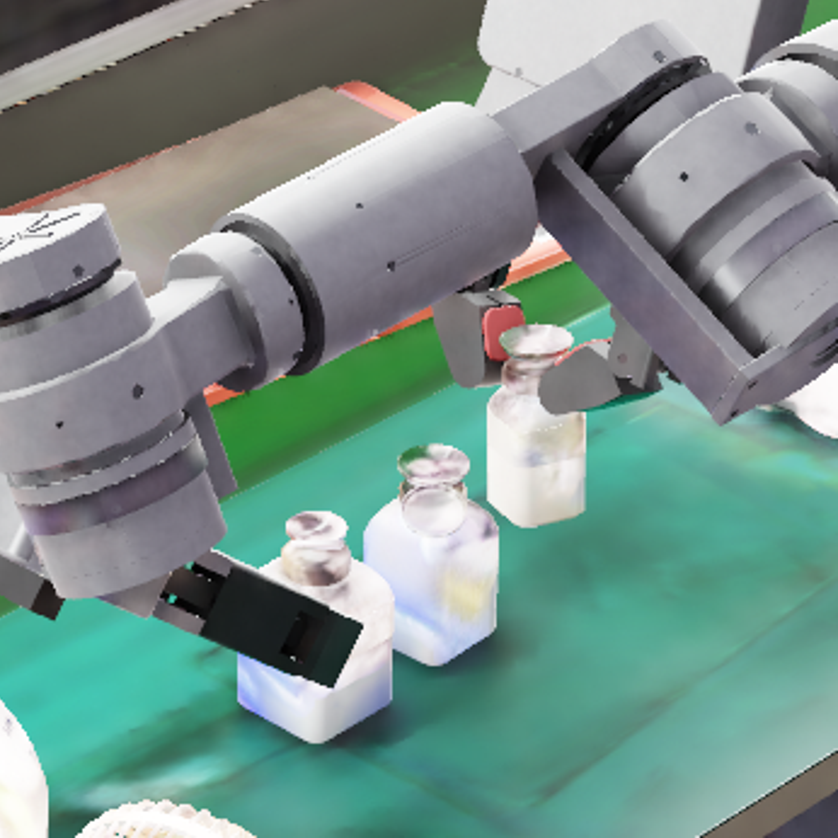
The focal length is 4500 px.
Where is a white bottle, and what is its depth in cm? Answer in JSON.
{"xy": [541, 451], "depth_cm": 250.6}
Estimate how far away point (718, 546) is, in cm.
258.4
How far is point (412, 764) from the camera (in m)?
2.401
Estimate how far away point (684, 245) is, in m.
1.895
